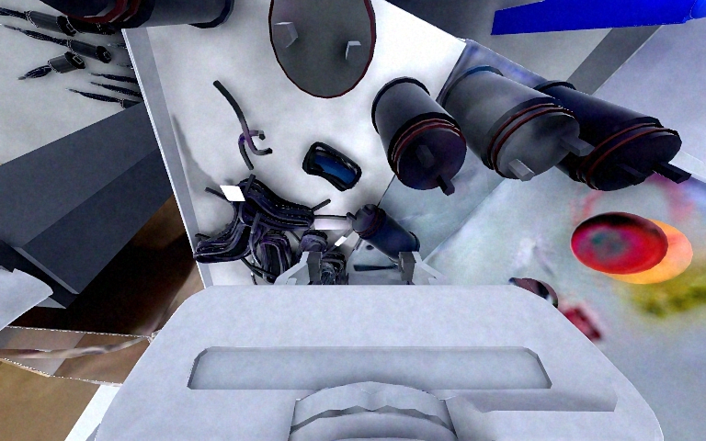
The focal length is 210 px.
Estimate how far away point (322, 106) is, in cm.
16.6
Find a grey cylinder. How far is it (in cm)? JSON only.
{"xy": [529, 139], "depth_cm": 9.8}
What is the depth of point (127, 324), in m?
0.42
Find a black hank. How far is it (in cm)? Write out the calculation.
Location: (260, 201)
Endpoints: (246, 195), (308, 228)
Size in the image = sqrt((308 - 246)**2 + (228 - 195)**2) = 70 px
True size ~ 7.3 cm
Depth = focal length * true size / size in the image = 210 * 7.3 / 70 = 21.9 cm
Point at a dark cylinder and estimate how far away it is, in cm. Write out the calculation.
Location: (389, 235)
Endpoints: (372, 246), (393, 218)
Size in the image = sqrt((393 - 372)**2 + (246 - 218)**2) = 35 px
True size ~ 3.9 cm
Depth = focal length * true size / size in the image = 210 * 3.9 / 35 = 23.4 cm
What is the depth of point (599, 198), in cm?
14.6
